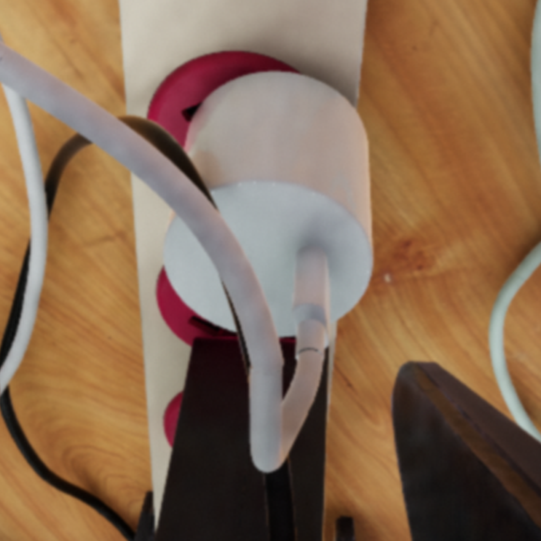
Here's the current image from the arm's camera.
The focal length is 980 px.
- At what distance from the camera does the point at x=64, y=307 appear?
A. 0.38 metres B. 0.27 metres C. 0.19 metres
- B. 0.27 metres
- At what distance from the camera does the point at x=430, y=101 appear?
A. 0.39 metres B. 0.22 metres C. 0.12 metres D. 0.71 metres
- B. 0.22 metres
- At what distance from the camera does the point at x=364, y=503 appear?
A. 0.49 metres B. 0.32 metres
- B. 0.32 metres
